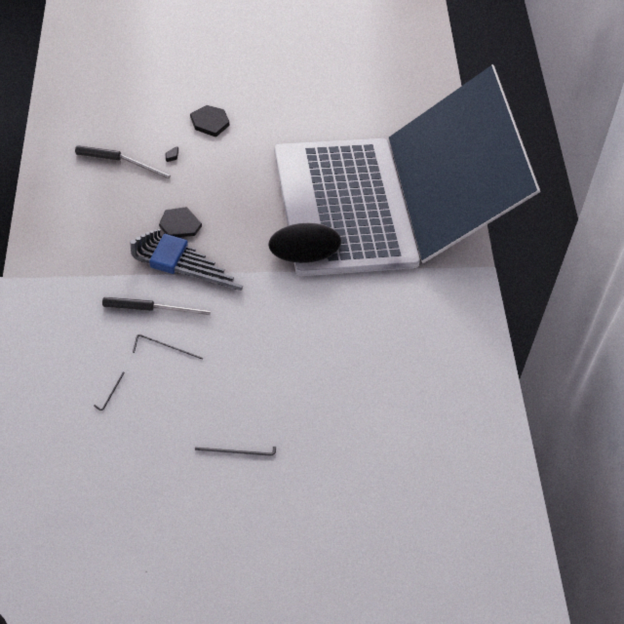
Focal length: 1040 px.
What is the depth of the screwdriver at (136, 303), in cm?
140.5
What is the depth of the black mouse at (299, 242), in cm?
145.3
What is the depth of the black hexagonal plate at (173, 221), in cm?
148.2
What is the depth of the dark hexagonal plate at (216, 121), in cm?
166.4
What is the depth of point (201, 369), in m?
1.37
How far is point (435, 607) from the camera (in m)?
1.20
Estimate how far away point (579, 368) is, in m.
1.59
